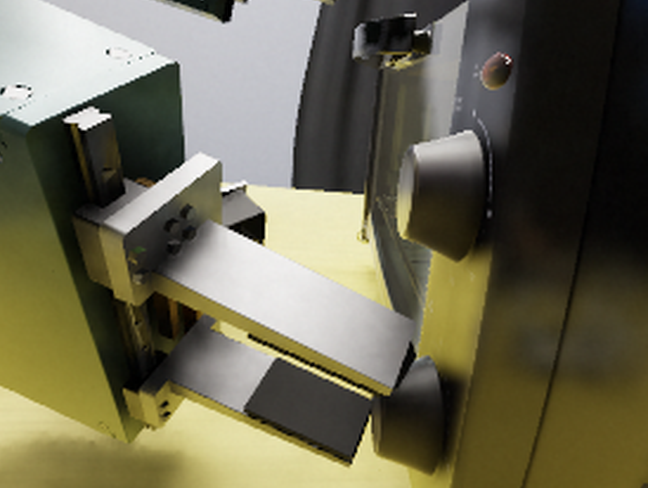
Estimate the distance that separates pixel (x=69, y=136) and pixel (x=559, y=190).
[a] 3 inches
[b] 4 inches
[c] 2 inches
b
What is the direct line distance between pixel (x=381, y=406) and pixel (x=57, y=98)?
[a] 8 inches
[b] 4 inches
b
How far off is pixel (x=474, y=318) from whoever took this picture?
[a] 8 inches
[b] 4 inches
b
